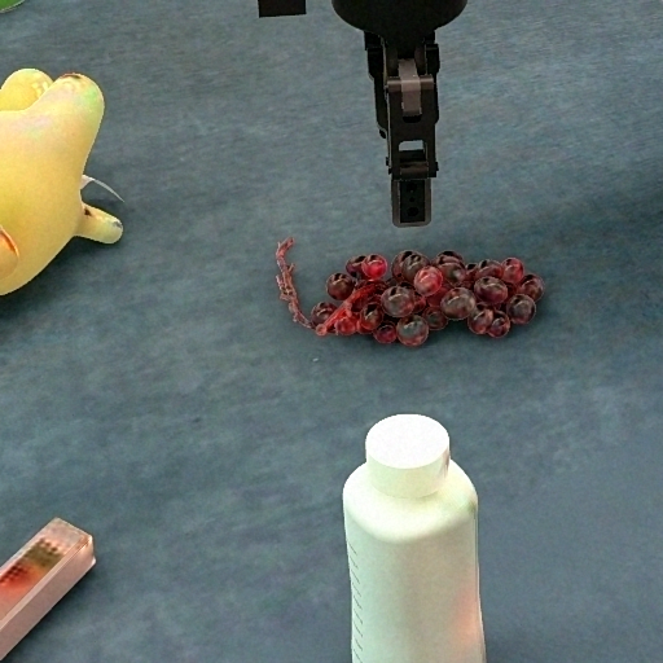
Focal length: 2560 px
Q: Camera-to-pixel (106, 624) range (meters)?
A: 1.32 meters
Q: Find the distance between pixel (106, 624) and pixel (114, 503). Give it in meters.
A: 0.10 meters
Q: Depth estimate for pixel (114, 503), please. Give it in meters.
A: 1.40 meters
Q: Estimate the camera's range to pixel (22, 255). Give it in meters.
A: 1.52 meters
